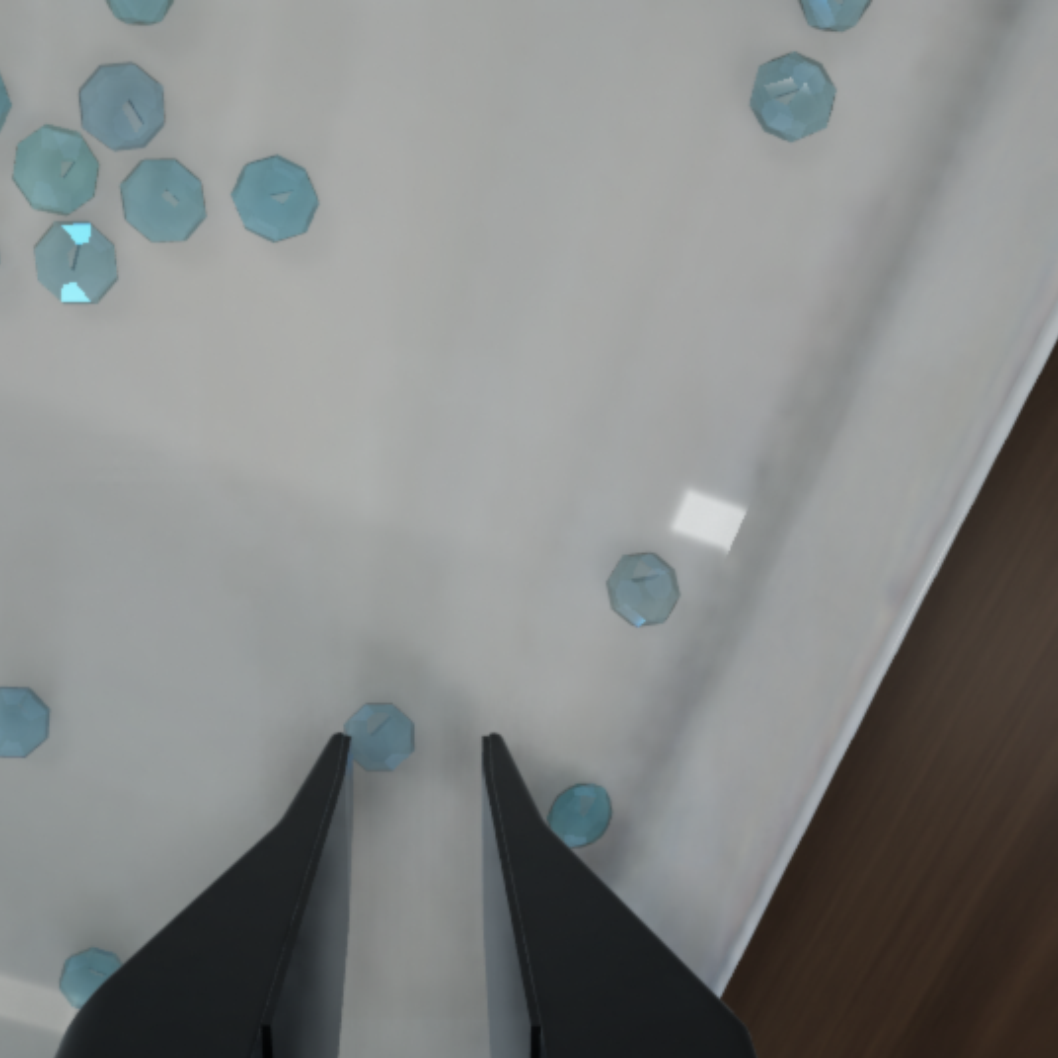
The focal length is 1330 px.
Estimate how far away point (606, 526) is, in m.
0.195
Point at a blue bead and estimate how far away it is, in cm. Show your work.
Location: (62, 261)
Edges: (75, 221), (75, 303)
Apparent size = 303 - 221 = 82 px
Actual size ≈ 1.0 cm
Depth = focal length * actual size / apparent size = 1330 * 1.0 / 82 = 16.2 cm
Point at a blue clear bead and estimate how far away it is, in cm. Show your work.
Location: (374, 737)
Edges: (355, 761), (404, 712)
Apparent size = sqrt((404 - 355)^2 + (761 - 712)^2) = 69 px
Actual size ≈ 1.0 cm
Depth = focal length * actual size / apparent size = 1330 * 1.0 / 69 = 19.3 cm
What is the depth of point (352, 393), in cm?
18.7
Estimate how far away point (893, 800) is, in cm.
21.5
